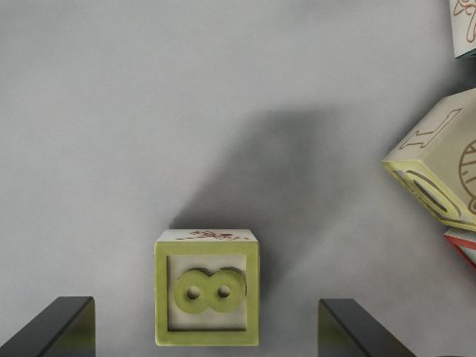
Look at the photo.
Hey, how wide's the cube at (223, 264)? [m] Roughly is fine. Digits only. 0.03
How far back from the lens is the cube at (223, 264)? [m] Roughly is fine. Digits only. 0.14
